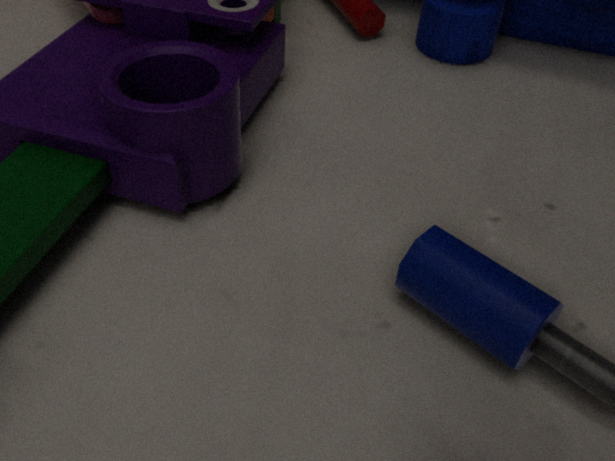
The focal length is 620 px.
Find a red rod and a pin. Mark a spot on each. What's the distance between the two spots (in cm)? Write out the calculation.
Red rod: pixel (350, 3), depth ≈ 23.2 cm
Pin: pixel (472, 302), depth ≈ 12.4 cm
Offset in the image plane ≈ 9.8 cm
Depth offset = 23.2 - 12.4 = 10.8 cm
Distance = √(offset in the image plane² + depth offset²) = √(9.8² + 10.8²) = 14.6 cm
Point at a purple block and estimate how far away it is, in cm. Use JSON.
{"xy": [154, 134], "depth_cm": 14.3}
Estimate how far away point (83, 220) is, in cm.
15.8
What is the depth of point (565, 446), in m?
0.116
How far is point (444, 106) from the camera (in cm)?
20.1
